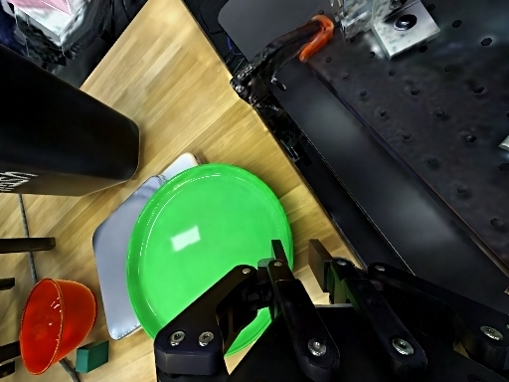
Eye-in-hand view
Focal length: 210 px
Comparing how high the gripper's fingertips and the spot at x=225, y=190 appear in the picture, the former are lower.
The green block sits 301 millimetres from the gripper's fingertips.
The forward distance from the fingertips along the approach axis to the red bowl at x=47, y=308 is 125 millimetres.
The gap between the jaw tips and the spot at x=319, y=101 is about 146 millimetres.
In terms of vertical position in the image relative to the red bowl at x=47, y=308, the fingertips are further up.
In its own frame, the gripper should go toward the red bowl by 341 millimetres left and 152 millimetres down.
